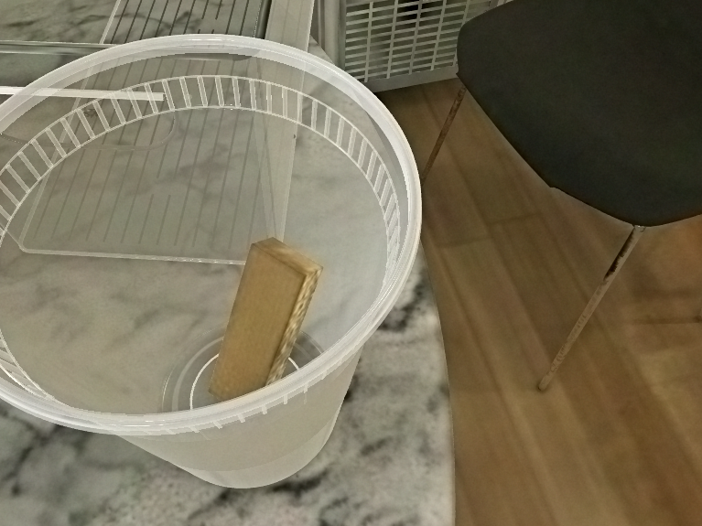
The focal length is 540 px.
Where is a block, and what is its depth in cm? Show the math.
Position in the image: (275, 285)
Edge pixels: (230, 313), (296, 338)
Span in pixels = sqrt((296 - 230)^2 + (338 - 313)^2) = 71 px
True span: about 2.9 cm
Distance from the camera = focal length * true span / span in pixels = 540 * 2.9 / 71 = 22.1 cm
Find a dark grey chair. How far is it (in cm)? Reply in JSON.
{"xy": [599, 102], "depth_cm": 75.7}
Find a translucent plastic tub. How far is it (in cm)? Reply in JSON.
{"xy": [91, 295], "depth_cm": 19.1}
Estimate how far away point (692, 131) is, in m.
0.744
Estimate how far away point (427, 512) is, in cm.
22.7
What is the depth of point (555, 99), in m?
0.748
